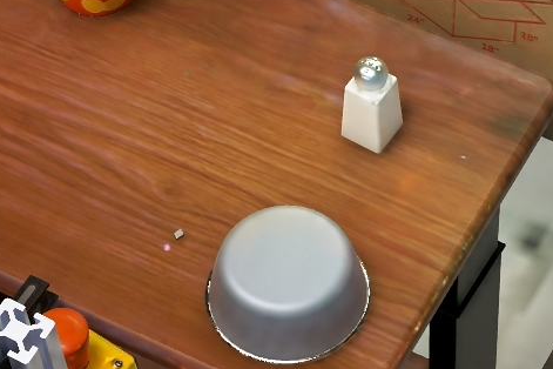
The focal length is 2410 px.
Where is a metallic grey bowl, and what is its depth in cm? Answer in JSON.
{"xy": [285, 308], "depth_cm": 165.9}
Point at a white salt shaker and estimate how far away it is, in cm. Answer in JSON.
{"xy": [359, 122], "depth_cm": 177.6}
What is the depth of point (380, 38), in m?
1.86
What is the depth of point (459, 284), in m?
1.94
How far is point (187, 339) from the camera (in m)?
1.70
